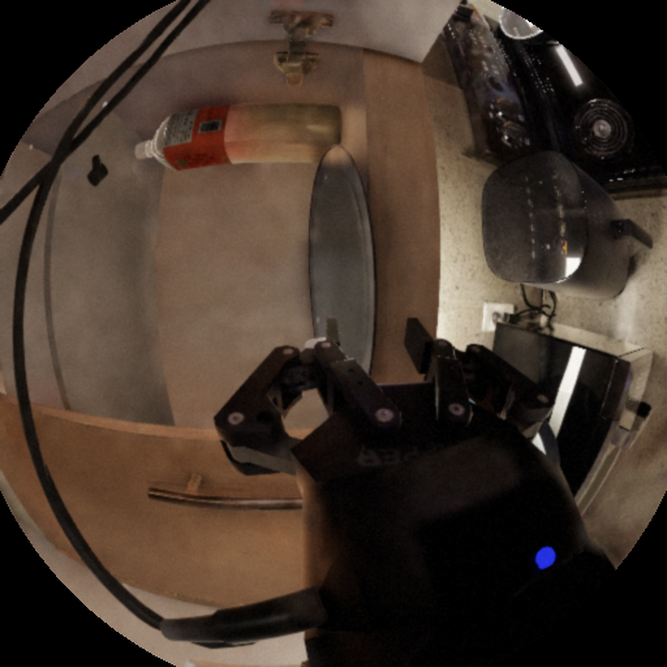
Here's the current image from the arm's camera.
**Which has the larger depth value, the surface at x=246, y=407 or the black air fryer seen at x=536, y=229?**
The black air fryer seen at x=536, y=229.

**Which has the larger depth value, the surface at x=421, y=141 or the surface at x=151, y=356?**
The surface at x=151, y=356.

**Which has the larger depth value, the surface at x=550, y=365 or the surface at x=166, y=369?**
The surface at x=166, y=369.

**Depth reading at the surface at x=240, y=177?**
Approx. 39.5 centimetres.

